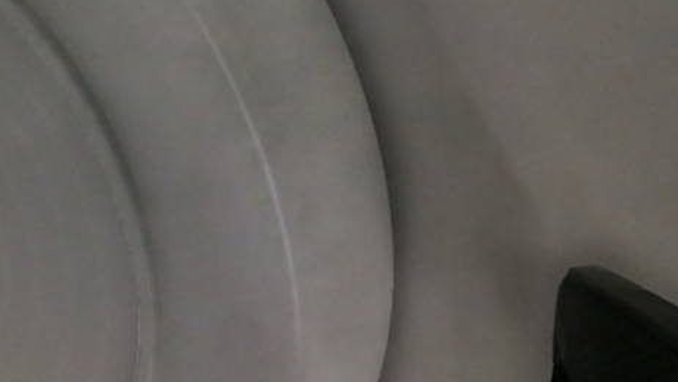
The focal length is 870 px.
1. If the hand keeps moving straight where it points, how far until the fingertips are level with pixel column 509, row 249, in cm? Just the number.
1.3
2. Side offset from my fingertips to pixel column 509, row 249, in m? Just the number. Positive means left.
-0.043
